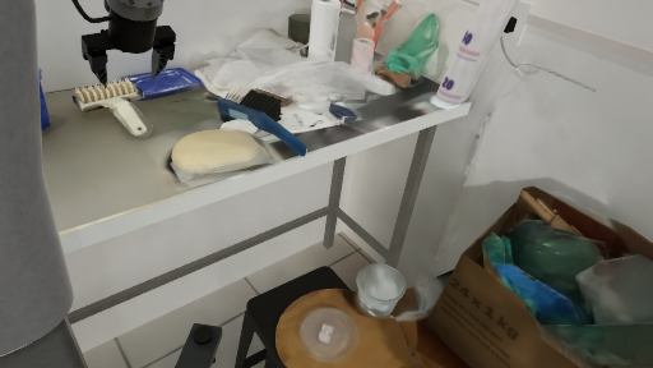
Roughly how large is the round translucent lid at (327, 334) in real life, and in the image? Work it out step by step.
True size: about 11.7 cm
Edges: (300, 334), (350, 334)
Size in pixels = 350 - 300 = 50 px
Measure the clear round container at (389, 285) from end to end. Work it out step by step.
True size: about 13.0 cm
Edges: (380, 263), (380, 316)
Size in pixels = 316 - 263 = 53 px
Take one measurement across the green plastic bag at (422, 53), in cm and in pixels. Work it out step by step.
True size: about 12.0 cm
Edges: (407, 37), (435, 67)
Size in pixels = sqrt((435 - 407)^2 + (67 - 37)^2) = 41 px
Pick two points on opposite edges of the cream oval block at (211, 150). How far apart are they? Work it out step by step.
True size: about 15.8 cm
Edges: (172, 159), (261, 139)
Size in pixels = sqrt((261 - 172)^2 + (159 - 139)^2) = 91 px
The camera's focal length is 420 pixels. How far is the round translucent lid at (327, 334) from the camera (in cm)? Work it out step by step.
Distance from the camera = focal length * true size / size in pixels = 420 * 11.7 / 50 = 98.3 cm
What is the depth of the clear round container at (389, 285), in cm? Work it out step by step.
Distance from the camera = focal length * true size / size in pixels = 420 * 13.0 / 53 = 103.0 cm
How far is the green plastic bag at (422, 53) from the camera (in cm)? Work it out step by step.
Distance from the camera = focal length * true size / size in pixels = 420 * 12.0 / 41 = 122.9 cm
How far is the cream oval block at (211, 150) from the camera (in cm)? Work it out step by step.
Distance from the camera = focal length * true size / size in pixels = 420 * 15.8 / 91 = 72.9 cm
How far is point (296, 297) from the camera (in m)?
1.066
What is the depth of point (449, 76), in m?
0.999
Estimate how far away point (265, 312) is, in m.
1.020
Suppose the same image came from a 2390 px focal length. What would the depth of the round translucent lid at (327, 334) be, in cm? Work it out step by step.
Distance from the camera = focal length * true size / size in pixels = 2390 * 11.7 / 50 = 559.3 cm
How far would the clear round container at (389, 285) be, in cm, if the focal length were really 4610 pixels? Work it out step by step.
Distance from the camera = focal length * true size / size in pixels = 4610 * 13.0 / 53 = 1130.8 cm
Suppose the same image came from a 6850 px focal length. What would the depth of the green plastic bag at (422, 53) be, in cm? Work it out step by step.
Distance from the camera = focal length * true size / size in pixels = 6850 * 12.0 / 41 = 2004.9 cm
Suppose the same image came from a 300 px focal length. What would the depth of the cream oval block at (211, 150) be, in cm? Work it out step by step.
Distance from the camera = focal length * true size / size in pixels = 300 * 15.8 / 91 = 52.1 cm
